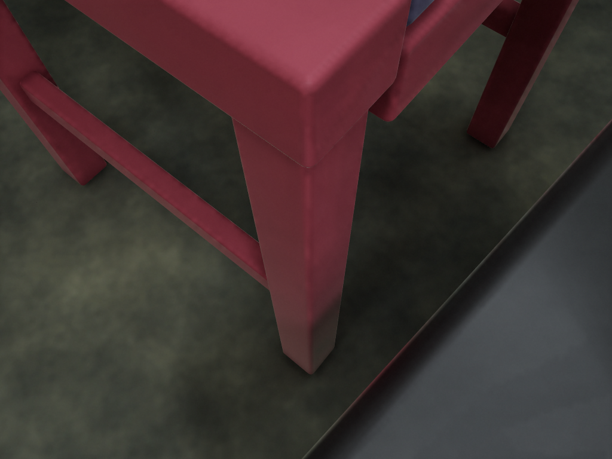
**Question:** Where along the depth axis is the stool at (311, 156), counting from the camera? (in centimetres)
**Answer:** 18.2 centimetres

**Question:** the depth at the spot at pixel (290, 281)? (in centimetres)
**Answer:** 33.8 centimetres

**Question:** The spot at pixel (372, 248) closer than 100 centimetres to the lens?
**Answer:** Yes

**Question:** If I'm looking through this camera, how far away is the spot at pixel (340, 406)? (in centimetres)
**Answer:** 55.7 centimetres

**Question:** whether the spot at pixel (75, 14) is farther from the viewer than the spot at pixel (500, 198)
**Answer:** Yes

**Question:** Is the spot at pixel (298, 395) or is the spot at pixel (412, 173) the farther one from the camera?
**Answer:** The spot at pixel (412, 173)

